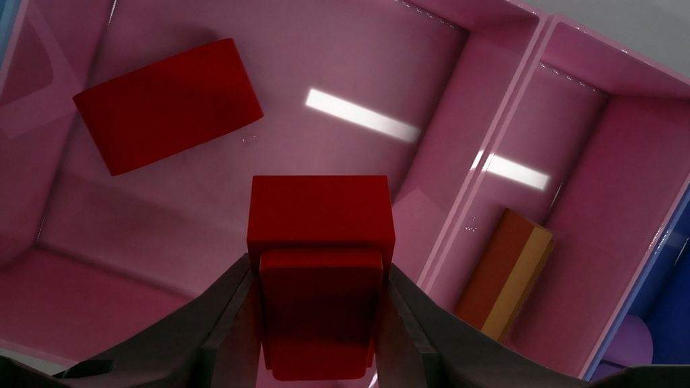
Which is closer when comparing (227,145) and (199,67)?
(199,67)

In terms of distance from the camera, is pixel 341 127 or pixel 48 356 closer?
pixel 48 356

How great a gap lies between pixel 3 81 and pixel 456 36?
174 mm

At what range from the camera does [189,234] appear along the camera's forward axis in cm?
24.7

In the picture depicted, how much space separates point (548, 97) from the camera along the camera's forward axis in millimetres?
250

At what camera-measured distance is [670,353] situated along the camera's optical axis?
0.260 meters

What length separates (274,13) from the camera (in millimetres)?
229

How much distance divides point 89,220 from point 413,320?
0.190 m

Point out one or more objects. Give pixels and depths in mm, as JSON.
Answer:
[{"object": "red toy brick", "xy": [325, 314], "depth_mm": 128}, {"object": "brown toy brick", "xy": [509, 277], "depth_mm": 234}]

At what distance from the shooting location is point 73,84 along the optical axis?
0.214 metres

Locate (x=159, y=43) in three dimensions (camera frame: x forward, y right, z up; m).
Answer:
(0.227, -0.078, 0.063)

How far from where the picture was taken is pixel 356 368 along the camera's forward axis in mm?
151

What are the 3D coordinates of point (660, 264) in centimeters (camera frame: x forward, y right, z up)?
(27.5, 16.0, -3.6)

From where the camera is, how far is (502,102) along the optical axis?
178 mm

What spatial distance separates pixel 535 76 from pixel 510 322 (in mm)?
112

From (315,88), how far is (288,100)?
0.042ft

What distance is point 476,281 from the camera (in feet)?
0.852

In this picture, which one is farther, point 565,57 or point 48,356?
point 565,57
